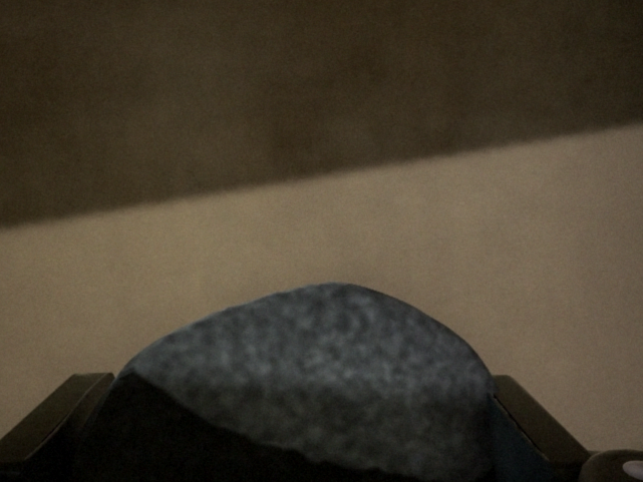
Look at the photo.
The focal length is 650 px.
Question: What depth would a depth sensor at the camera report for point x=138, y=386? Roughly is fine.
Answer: 0.08 m.

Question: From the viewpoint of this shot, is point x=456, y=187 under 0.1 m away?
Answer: No.

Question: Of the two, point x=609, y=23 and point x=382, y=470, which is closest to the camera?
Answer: Point x=382, y=470.

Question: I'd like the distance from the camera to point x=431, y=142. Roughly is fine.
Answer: 0.17 m.

